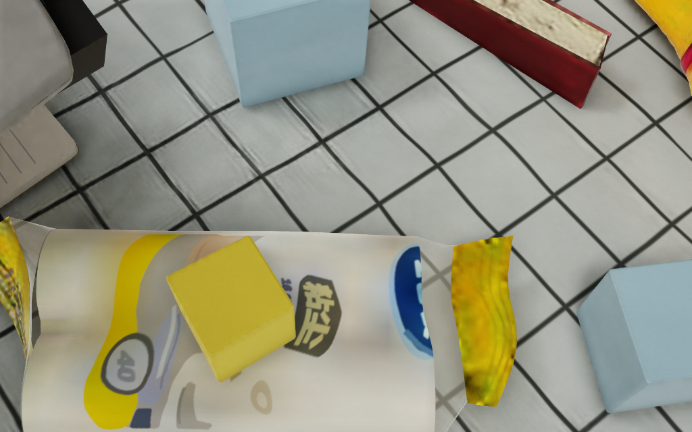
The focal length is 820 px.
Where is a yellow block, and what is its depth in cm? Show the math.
Location: (235, 309)
Edges: (191, 330), (280, 283)
Apparent size = √((280 − 191)² + (330 − 283)²) = 101 px
True size ≈ 3.6 cm
Distance from the camera = focal length × true size ÷ apparent size = 820 × 3.6 ÷ 101 = 29.2 cm
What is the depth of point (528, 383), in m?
0.368
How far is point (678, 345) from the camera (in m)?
0.325
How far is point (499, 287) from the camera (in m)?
0.355
